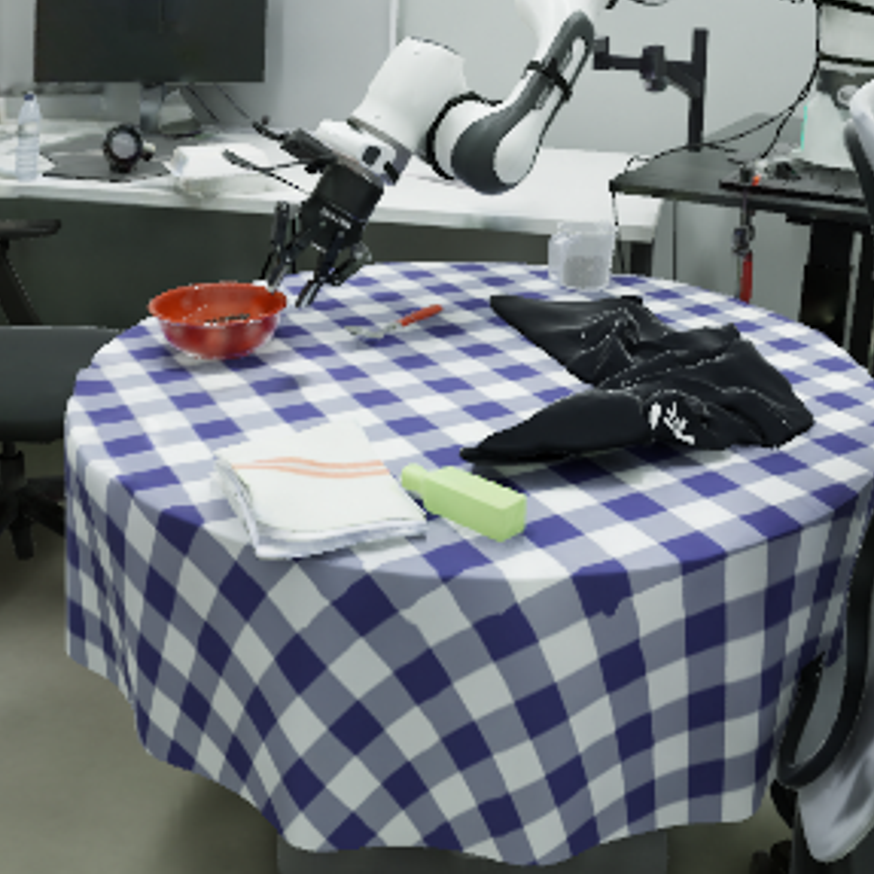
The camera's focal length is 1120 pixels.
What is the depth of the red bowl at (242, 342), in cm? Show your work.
Physical span ≈ 13.9 cm
Edges: (158, 321), (279, 321)
Span in the image = 279 - 158 = 121 px
Distance from the camera = focal length * physical span / span in the image = 1120 * 13.9 / 121 = 128.7 cm
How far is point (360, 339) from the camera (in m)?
1.338
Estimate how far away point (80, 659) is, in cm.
112.3
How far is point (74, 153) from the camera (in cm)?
247.4
